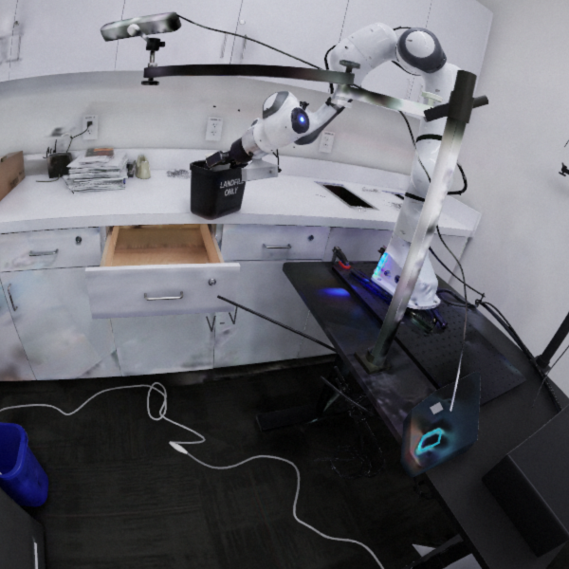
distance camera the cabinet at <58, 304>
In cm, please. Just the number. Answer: 107.3
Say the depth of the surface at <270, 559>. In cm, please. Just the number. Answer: 89.1
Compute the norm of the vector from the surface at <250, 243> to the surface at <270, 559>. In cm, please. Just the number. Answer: 113.6
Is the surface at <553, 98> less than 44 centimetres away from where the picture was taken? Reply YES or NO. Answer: NO
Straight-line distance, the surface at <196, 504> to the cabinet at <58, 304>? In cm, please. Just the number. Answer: 89.4
